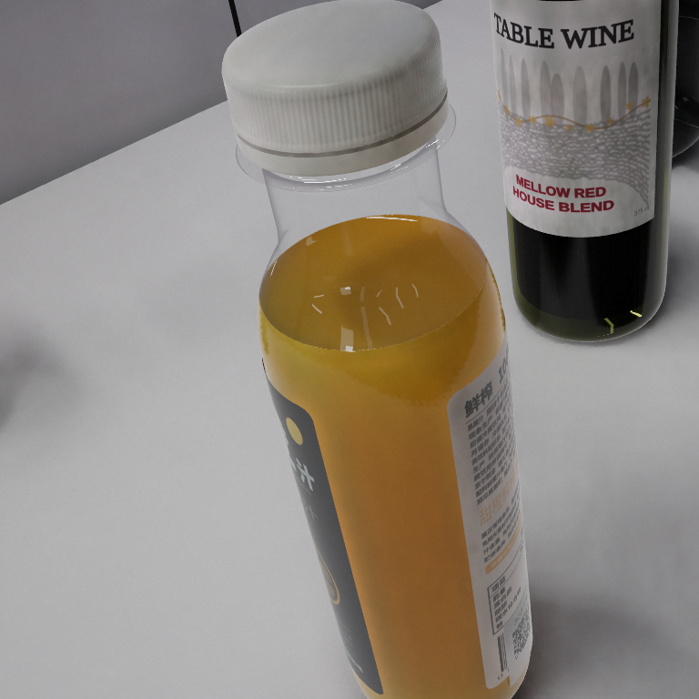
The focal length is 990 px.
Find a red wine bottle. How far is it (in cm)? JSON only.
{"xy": [609, 148], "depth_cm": 33.0}
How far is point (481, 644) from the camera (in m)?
0.246
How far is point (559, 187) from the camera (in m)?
0.343
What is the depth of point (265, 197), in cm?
51.6
